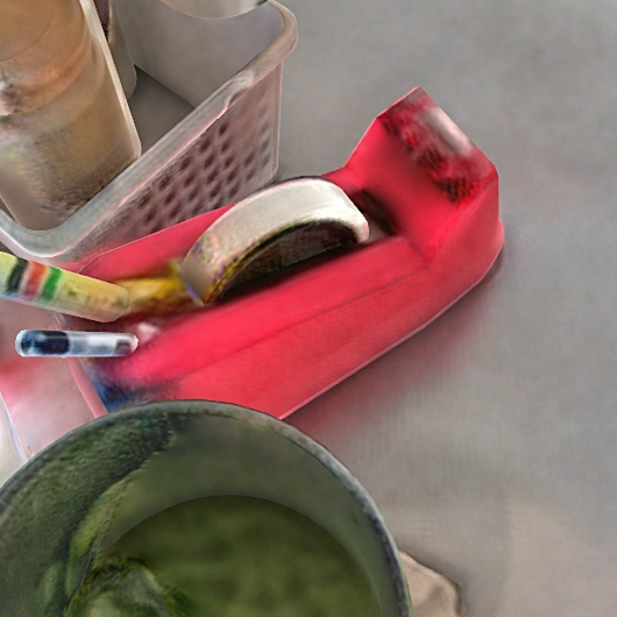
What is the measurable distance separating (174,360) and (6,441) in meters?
0.068

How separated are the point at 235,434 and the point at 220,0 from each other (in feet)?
0.532

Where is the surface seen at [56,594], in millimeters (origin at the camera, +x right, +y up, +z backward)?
(-99, -111, -387)

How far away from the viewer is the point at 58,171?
0.382 metres

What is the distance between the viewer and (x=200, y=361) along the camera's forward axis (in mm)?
368

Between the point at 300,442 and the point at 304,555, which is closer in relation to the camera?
the point at 300,442

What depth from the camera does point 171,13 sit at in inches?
19.07

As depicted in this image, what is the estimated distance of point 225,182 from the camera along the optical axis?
0.464 m

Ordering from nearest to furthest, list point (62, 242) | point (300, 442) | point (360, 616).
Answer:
point (300, 442), point (62, 242), point (360, 616)

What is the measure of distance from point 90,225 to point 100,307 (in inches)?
1.40

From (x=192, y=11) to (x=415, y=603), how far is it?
260mm

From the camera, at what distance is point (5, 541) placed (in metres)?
0.341

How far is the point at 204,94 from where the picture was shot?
1.702 feet

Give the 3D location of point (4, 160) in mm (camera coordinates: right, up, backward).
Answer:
(-120, 58, -372)

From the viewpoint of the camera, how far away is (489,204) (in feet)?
1.358

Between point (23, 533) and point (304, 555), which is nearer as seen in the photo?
point (23, 533)

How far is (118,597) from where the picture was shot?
0.386m

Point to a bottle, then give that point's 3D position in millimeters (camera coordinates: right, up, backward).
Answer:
[37, 75], at (-98, 84, -338)
